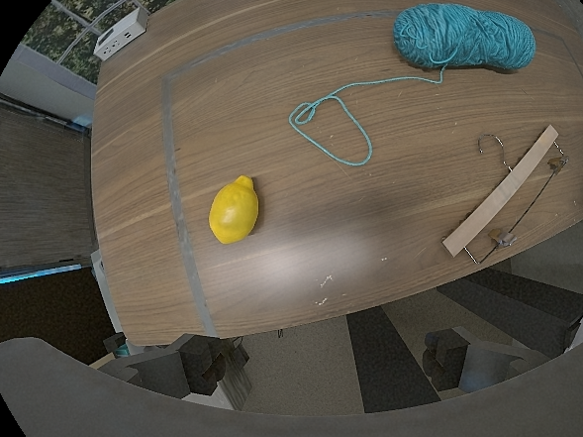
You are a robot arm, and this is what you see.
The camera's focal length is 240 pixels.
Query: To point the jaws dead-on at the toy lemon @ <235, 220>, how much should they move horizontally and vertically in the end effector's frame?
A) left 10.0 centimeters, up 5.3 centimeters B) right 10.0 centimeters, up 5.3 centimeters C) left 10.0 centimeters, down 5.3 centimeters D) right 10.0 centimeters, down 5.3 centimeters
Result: A) left 10.0 centimeters, up 5.3 centimeters
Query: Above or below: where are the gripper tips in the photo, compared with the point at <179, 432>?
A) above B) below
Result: A) above
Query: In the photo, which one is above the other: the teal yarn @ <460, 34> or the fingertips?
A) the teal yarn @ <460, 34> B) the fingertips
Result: A) the teal yarn @ <460, 34>
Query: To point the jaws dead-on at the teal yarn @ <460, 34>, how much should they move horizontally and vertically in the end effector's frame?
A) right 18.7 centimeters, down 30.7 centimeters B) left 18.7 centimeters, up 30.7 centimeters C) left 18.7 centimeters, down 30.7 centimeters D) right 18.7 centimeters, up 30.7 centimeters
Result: D) right 18.7 centimeters, up 30.7 centimeters
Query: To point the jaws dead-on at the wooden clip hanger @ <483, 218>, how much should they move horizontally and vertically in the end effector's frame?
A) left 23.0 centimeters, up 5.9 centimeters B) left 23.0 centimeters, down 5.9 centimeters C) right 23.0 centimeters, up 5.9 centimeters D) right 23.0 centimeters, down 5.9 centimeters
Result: C) right 23.0 centimeters, up 5.9 centimeters
